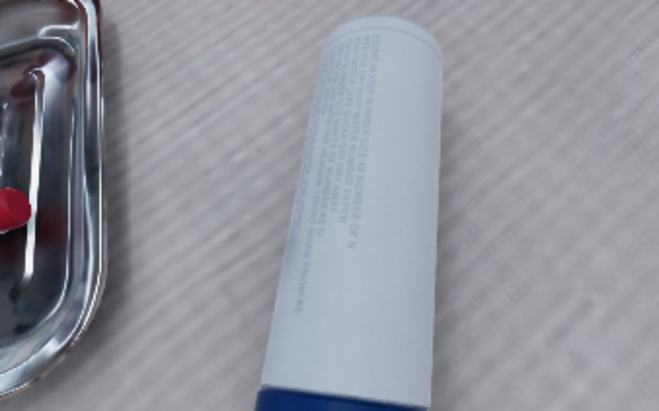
Going by depth from the camera, is the surface at (166, 47) the nearer one relative to the surface at (369, 347)?
1: Yes
2: No
-> 2: No
What depth would a depth sensor at the camera report for the surface at (330, 14)?
1: 204 mm
2: 410 mm
3: 1656 mm
4: 824 mm
-> 1: 204 mm
which is deeper the surface at (4, 82) or the surface at (486, 283)
1: the surface at (4, 82)
2: the surface at (486, 283)
-> 1: the surface at (4, 82)
Depth to the surface at (427, 189), please.
1: 124 mm
2: 58 mm
-> 1: 124 mm
Please estimate how far the surface at (330, 14) lies from the surface at (486, 283).
1: 40 mm
2: 91 mm
3: 137 mm
4: 60 mm
-> 3: 137 mm
If I'm looking through this camera, how far away is the surface at (119, 320)?
1: 83 mm
2: 157 mm
-> 2: 157 mm
